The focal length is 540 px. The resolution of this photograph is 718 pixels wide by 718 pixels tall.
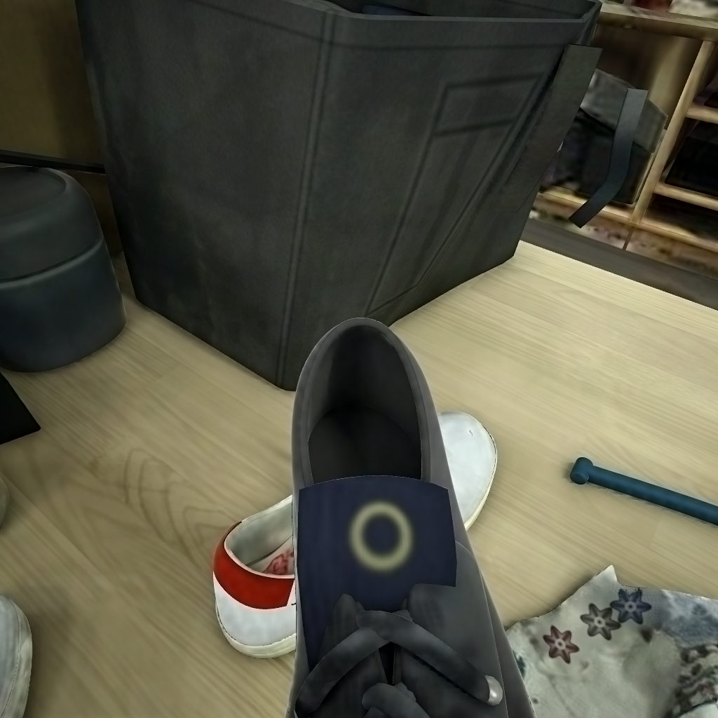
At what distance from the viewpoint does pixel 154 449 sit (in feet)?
1.437

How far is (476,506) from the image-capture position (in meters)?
0.387

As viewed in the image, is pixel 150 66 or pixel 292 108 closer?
pixel 292 108

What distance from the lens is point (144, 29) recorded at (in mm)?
378

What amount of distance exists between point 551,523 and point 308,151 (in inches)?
12.33

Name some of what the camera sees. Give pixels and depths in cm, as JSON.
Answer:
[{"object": "dark shoe", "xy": [393, 536], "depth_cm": 12.9}, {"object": "dark blue round container", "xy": [85, 292], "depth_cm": 48.1}]

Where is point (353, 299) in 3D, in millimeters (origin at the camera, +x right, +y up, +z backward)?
(-5, 49, -434)

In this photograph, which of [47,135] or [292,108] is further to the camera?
[47,135]

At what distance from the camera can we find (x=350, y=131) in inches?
12.15

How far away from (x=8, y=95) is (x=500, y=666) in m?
0.599

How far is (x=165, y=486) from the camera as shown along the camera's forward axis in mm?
412

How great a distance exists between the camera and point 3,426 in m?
0.431

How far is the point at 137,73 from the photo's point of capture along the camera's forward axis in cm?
40.5

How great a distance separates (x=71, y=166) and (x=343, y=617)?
0.530m

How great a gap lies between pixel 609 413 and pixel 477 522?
182 mm

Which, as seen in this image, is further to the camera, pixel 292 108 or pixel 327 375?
pixel 292 108

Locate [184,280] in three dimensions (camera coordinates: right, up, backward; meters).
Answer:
(-0.162, 0.072, -0.496)

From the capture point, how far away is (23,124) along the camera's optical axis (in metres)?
0.512
